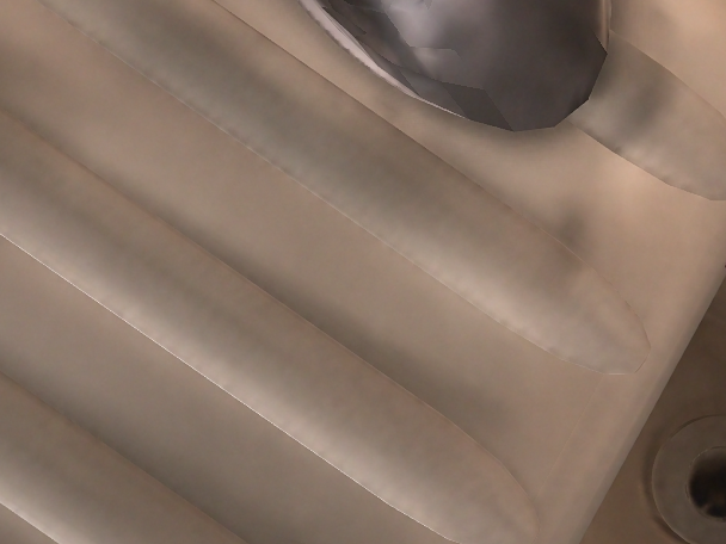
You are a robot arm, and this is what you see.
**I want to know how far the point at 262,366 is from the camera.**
~12.4 centimetres.

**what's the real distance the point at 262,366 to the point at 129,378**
~1.7 centimetres.

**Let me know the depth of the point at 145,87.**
~12.9 centimetres.

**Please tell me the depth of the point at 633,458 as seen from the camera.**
~39.1 centimetres.

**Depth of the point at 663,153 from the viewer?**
~12.8 centimetres.

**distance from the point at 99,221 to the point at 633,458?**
~30.7 centimetres.

